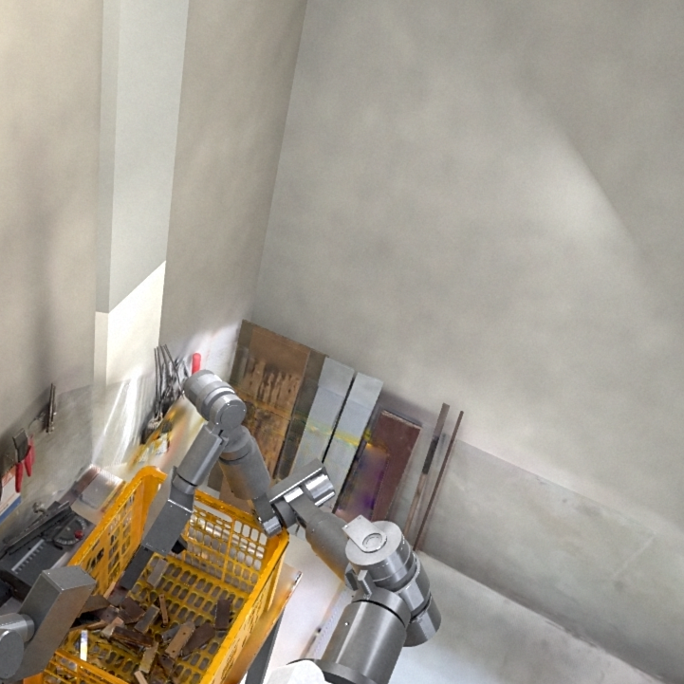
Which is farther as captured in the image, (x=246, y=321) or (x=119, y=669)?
(x=246, y=321)

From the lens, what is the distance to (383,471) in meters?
2.76

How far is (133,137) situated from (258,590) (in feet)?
2.60

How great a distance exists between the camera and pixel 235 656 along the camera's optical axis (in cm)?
182.9

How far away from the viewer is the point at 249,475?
1640mm

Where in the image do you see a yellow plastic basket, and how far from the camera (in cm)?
(270,567), 174.3 cm

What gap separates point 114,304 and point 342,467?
44.02 inches

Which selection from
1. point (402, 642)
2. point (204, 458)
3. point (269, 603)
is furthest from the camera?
point (269, 603)

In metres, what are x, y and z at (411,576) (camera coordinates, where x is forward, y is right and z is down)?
(1.389, 0.096, 0.327)

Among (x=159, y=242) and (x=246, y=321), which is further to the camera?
(x=246, y=321)

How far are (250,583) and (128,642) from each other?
0.846ft

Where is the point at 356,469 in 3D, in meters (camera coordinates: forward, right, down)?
(2.786, 0.040, 0.357)

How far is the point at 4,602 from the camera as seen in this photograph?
6.039 ft

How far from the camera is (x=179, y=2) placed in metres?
1.54

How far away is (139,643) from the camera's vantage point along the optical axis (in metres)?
1.81

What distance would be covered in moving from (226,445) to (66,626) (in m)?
0.37

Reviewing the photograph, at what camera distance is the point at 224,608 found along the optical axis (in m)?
1.91

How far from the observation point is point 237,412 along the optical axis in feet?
5.05
